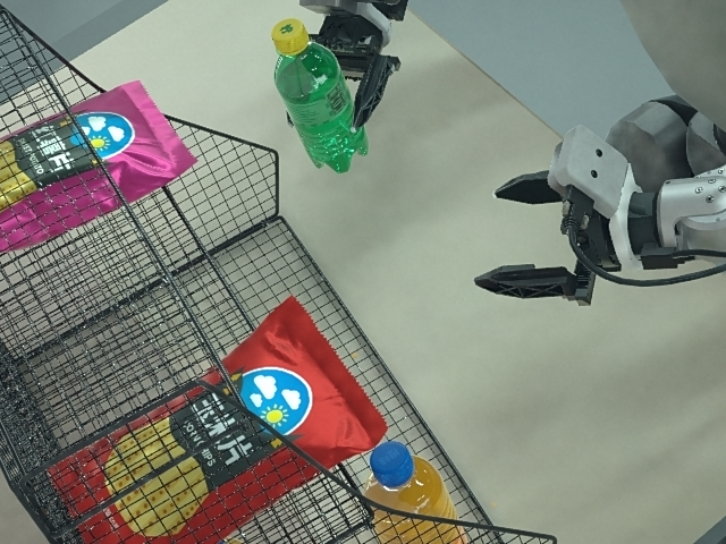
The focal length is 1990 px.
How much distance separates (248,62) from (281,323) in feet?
2.014

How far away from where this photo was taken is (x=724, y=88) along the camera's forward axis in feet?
5.325

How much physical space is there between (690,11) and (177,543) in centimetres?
58.9

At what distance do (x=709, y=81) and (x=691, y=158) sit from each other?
0.200 meters

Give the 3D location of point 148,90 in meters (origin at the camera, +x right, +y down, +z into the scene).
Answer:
(-0.213, -0.180, 1.969)

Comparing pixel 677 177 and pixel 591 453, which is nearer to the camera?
pixel 591 453

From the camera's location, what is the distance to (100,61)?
2.016 meters

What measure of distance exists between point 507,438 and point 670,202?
266 mm

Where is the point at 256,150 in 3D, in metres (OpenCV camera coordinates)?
(-0.100, -0.115, 1.875)

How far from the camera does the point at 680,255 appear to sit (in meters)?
1.418

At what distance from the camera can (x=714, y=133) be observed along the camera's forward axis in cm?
179.3

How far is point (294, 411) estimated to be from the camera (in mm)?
1337

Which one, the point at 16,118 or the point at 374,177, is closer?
the point at 374,177

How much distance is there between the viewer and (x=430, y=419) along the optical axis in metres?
1.618

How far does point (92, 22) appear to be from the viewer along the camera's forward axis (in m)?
3.315

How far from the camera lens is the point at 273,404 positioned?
4.413ft

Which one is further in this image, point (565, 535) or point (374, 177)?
point (374, 177)
